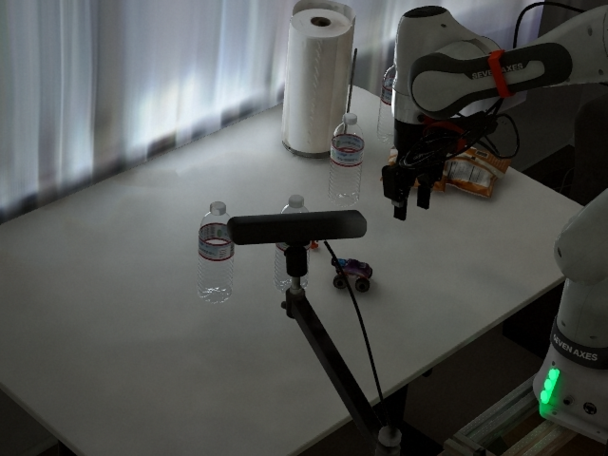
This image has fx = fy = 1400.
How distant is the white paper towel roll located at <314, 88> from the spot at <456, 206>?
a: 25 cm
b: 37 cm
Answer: b
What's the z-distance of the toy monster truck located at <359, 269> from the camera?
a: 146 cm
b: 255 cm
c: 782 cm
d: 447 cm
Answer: b
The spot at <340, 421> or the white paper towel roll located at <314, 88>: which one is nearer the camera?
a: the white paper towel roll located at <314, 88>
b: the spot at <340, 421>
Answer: b
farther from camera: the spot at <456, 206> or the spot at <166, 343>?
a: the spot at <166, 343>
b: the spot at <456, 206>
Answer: b
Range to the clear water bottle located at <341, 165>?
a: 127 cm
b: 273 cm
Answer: b
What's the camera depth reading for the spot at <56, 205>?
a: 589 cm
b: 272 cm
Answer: b
